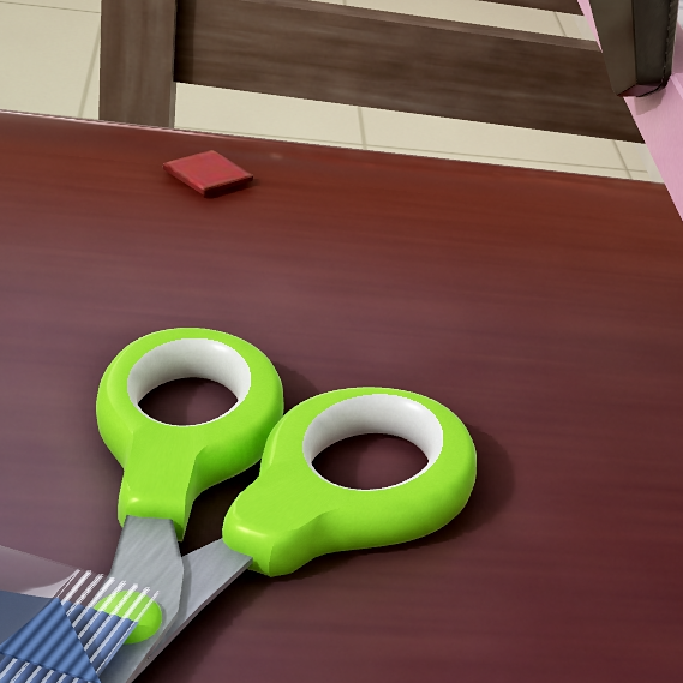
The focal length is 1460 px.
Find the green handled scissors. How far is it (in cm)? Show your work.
Position in the image: (283, 505)
Endpoints: (117, 508), (453, 518)
Span in pixels = sqrt((453 - 117)^2 + (518 - 508)^2) = 336 px
True span: about 5.4 cm
Distance = focal length * true span / span in pixels = 1460 * 5.4 / 336 = 23.5 cm
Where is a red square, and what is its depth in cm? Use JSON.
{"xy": [219, 174], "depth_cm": 33.3}
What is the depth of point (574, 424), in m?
0.279
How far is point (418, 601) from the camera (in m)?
0.230
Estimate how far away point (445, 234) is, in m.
0.333
